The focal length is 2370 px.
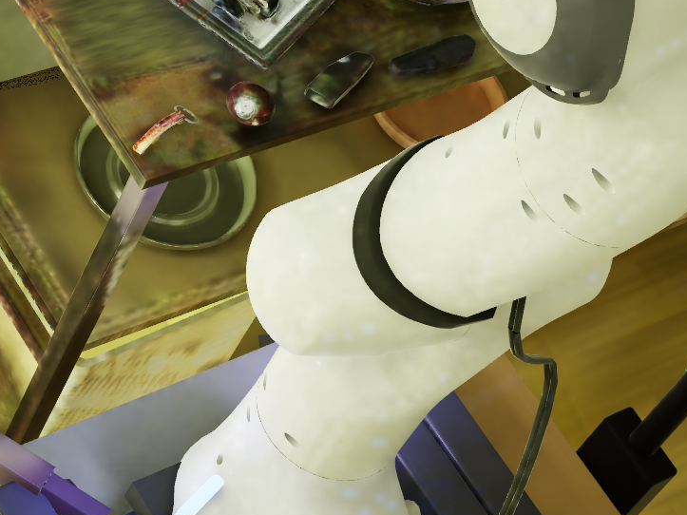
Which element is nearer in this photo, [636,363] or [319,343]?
[319,343]

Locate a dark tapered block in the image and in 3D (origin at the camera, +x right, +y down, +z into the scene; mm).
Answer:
(332,85), at (-11, -162, 2229)

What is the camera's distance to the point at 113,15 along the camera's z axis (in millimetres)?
2202

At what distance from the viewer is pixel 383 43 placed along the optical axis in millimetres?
2309

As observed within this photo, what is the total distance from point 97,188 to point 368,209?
44.11 inches

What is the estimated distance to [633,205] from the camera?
129.1cm

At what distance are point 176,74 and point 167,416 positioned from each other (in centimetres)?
44.8

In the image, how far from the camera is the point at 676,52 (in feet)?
4.100

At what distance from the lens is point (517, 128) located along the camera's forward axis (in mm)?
1333

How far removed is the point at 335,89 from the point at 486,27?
3.288ft

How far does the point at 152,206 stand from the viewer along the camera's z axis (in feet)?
7.117

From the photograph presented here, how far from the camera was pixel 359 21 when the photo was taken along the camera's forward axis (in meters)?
2.314

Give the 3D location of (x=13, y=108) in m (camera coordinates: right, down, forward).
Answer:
(-0.353, -0.159, 2.533)

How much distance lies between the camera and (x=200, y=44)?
2.221 meters

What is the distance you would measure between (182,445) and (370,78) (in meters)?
0.559

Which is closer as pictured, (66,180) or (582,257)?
(582,257)

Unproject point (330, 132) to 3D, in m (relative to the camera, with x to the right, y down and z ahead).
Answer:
(-0.015, -0.141, 2.677)

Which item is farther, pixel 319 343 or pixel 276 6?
pixel 276 6

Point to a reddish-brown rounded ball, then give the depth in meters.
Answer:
[241,102], 2.162 meters
